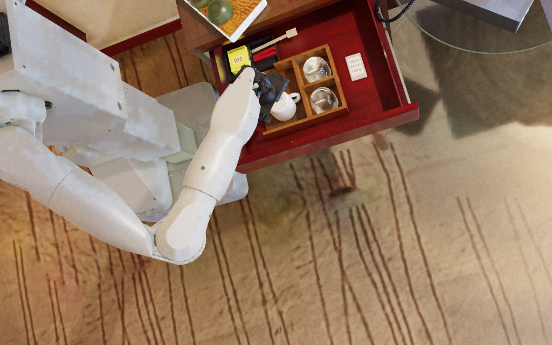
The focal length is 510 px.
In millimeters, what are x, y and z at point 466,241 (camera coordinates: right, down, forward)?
(755, 274, 2037)

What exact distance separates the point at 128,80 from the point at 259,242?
1060 mm

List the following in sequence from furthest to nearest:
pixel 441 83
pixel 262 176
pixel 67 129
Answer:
pixel 262 176, pixel 441 83, pixel 67 129

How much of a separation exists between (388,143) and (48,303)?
1788mm

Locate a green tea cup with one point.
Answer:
(215, 8)

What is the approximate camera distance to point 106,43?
2.514 meters

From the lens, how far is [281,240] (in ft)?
7.347

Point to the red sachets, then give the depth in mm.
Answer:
(267, 53), 1620 mm

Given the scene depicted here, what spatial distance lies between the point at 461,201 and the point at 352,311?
62.7 centimetres

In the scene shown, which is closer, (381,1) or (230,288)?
(381,1)

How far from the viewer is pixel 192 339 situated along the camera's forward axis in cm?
228.4

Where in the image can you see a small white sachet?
(359, 73)

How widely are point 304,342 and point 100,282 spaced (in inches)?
40.02

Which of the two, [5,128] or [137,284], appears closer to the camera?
[5,128]

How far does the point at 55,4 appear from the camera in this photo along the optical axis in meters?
2.122

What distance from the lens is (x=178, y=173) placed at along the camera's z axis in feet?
7.033

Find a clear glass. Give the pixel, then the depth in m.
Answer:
(317, 66), 1.497 m

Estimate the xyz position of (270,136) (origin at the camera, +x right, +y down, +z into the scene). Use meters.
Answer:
(-0.016, -0.110, 1.570)

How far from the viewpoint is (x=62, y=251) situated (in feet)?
8.289

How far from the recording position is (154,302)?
2.358 metres

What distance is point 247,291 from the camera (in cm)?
224.8
